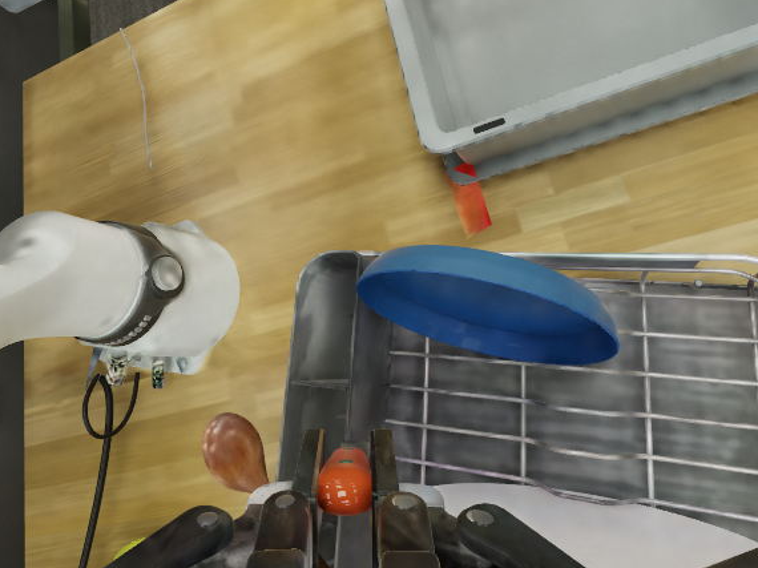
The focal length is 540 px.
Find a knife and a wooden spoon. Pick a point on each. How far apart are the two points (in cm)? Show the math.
Knife: pixel (339, 472), depth ≈ 15.0 cm
Wooden spoon: pixel (228, 438), depth ≈ 37.1 cm
Offset in the image plane ≈ 11.5 cm
Depth offset = 37.1 - 15.0 = 22.1 cm
Total distance = sqrt(offset in the image plane^2 + depth offset^2) = sqrt(11.5^2 + 22.1^2) = 24.9 cm
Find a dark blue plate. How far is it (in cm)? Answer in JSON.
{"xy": [521, 315], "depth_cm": 41.4}
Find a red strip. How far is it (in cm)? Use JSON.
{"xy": [476, 218], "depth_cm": 54.6}
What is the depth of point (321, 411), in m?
0.465
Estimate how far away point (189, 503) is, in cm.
60.3
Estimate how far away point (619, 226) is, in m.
0.497
